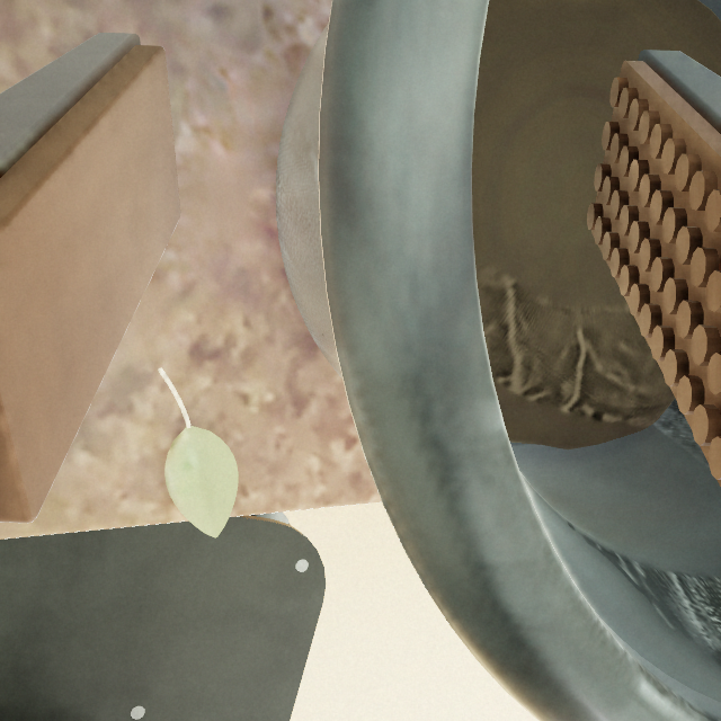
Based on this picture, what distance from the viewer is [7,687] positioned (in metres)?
0.694

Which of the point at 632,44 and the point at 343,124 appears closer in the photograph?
the point at 343,124

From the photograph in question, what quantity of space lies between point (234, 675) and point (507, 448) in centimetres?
73.9

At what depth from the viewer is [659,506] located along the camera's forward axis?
8.03 inches

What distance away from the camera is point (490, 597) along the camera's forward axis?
10.1 cm

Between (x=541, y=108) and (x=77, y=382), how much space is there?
6.85 inches

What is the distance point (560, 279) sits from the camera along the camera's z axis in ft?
0.726

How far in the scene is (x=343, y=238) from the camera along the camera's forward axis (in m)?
0.093

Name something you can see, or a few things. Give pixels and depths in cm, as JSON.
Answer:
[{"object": "green leaf", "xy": [190, 472], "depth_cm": 21.9}]

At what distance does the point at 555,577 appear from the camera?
0.102 meters

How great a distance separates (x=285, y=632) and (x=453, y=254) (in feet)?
2.442

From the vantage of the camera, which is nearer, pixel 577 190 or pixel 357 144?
pixel 357 144

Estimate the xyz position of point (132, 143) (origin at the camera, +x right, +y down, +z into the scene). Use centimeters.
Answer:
(-2.2, -2.1, 7.9)

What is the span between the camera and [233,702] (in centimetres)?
77.3

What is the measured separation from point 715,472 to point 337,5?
0.210 feet

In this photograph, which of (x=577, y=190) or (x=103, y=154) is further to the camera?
(x=577, y=190)

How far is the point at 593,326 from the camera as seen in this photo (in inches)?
8.97

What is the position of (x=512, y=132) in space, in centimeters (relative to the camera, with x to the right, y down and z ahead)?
(3.8, -5.7, 21.0)
